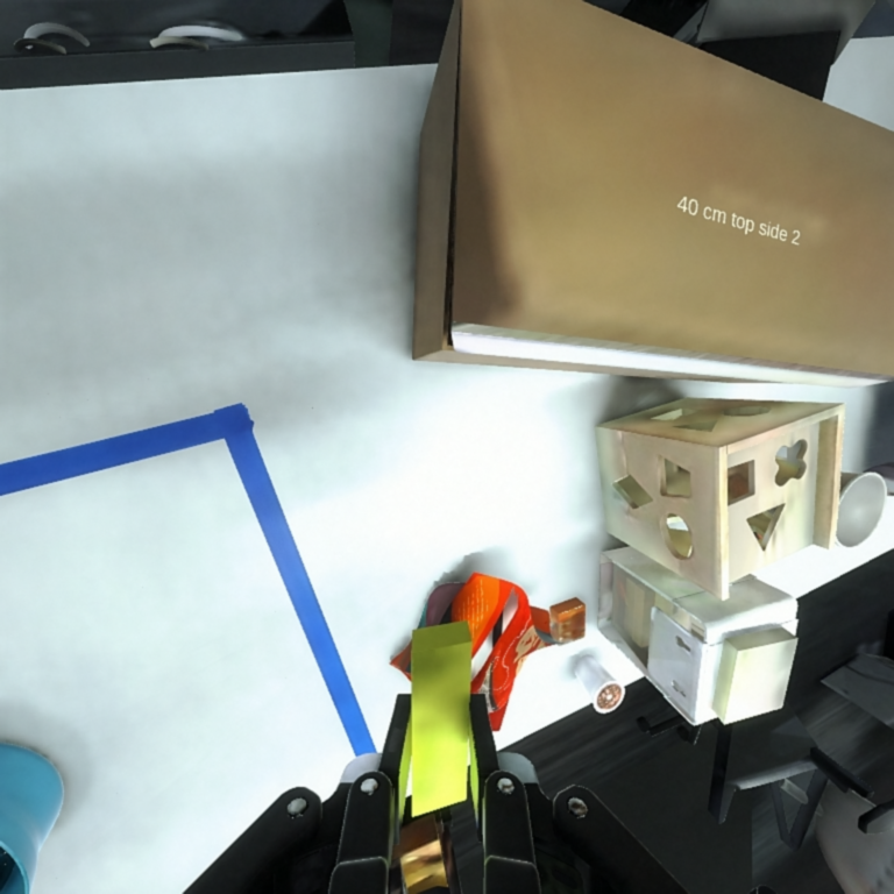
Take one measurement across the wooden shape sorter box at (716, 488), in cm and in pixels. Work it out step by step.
True size: about 20.5 cm
Endpoints: (712, 594), (720, 398)
Size in pixels = sqrt((720 - 712)^2 + (594 - 398)^2) = 196 px
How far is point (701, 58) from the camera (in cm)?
20.4
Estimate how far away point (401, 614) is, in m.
0.366
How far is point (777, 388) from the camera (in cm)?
44.8
